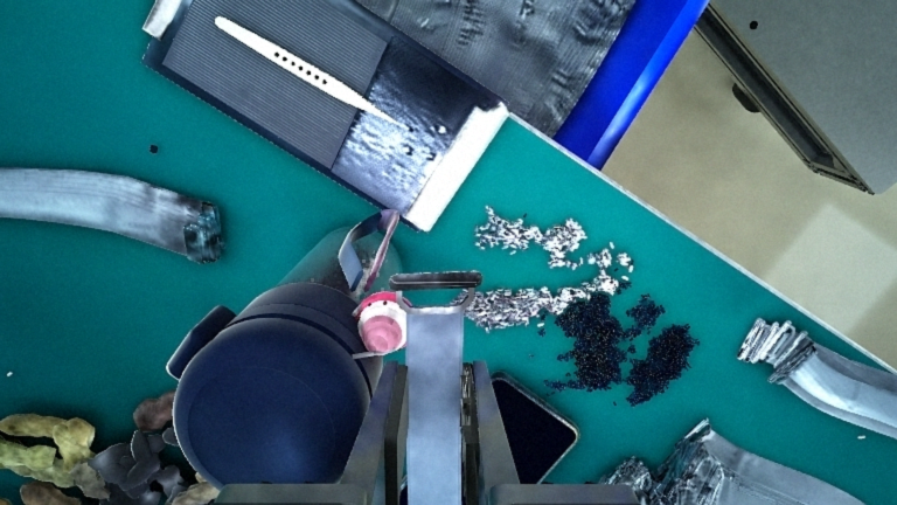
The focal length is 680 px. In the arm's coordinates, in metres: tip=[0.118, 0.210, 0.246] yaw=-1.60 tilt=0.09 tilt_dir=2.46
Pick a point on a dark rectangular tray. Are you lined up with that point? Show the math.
Dark rectangular tray: pixel (433, 109)
Spot straight below the gripper: (463, 203)
Offset right in the image ≈ -0.019 m
Offset up in the image ≈ 0.063 m
Image right, in the arm's axes = (cos(yaw), sin(yaw)) = (cos(-1.60), sin(-1.60)) = (-0.029, -1.000)
Image up, in the arm's axes = (-sin(yaw), cos(yaw)) = (1.000, -0.029)
Move = offset right * image right + offset up * image up = -0.019 * (-0.029, -1.000) + 0.063 * (1.000, -0.029) = (0.064, 0.017) m
Target = tip + move = (0.118, 0.210) + (0.064, 0.017) = (0.182, 0.227) m
Length of the move = sqrt(0.064^2 + 0.017^2) = 0.066 m
Lined up (within 0.02 m)? 0.066 >= 0.02, so no
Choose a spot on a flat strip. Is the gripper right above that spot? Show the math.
Flat strip: pixel (828, 386)
Spot straight below the gripper: (463, 203)
Offset right in the image ≈ 0.252 m
Offset up in the image ≈ -0.123 m
Image right, in the arm's axes = (cos(yaw), sin(yaw)) = (cos(-1.60), sin(-1.60)) = (-0.029, -1.000)
Image up, in the arm's axes = (-sin(yaw), cos(yaw)) = (1.000, -0.029)
Move = offset right * image right + offset up * image up = 0.252 * (-0.029, -1.000) + (-0.123) * (1.000, -0.029) = (-0.130, -0.248) m
Target = tip + move = (0.118, 0.210) + (-0.130, -0.248) = (-0.012, -0.038) m
Length of the move = sqrt((-0.130)^2 + (-0.248)^2) = 0.280 m
Lined up (within 0.02 m)? 0.280 >= 0.02, so no
